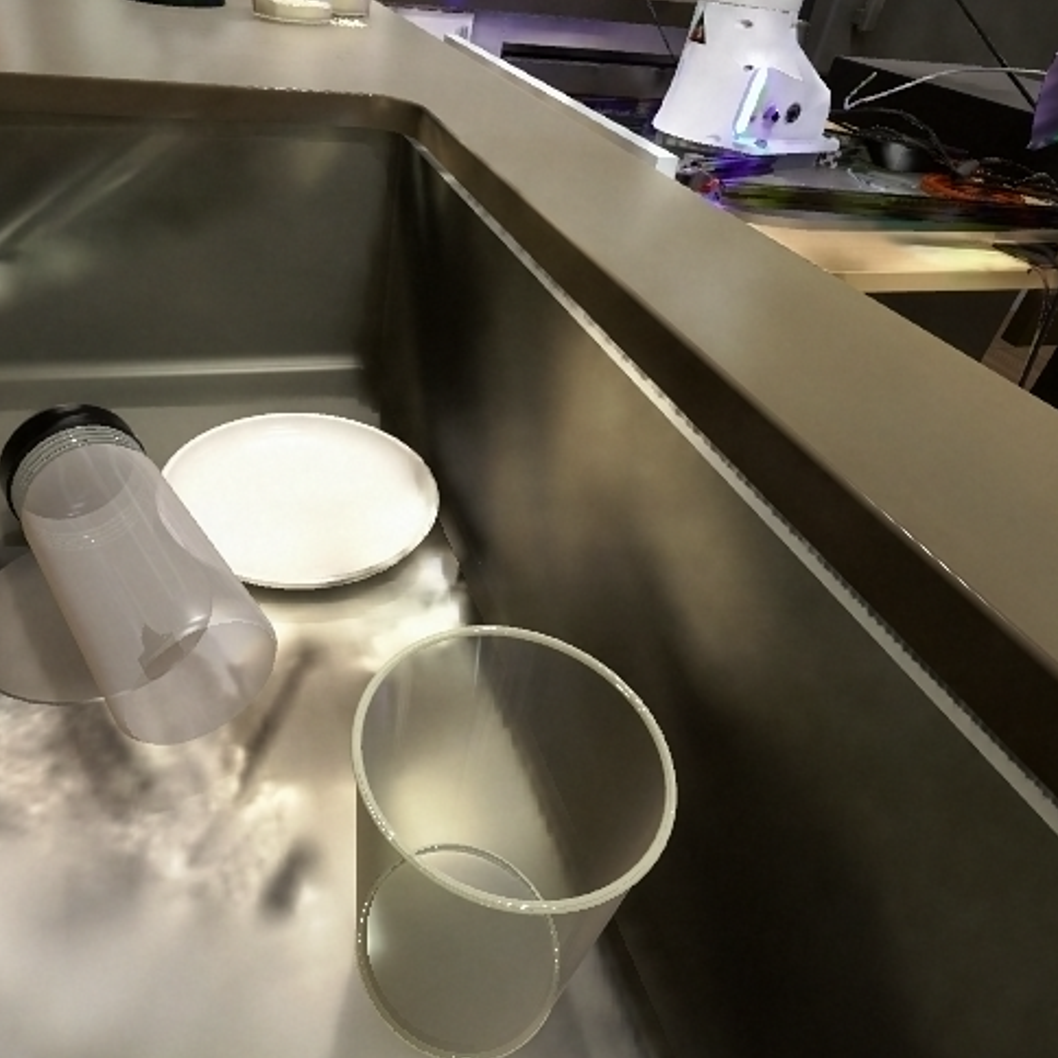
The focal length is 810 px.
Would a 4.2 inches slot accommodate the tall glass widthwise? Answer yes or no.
yes

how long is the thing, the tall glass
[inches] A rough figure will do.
approximately 5 inches

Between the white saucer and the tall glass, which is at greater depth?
the white saucer

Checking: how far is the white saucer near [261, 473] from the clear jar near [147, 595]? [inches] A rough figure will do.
approximately 7 inches

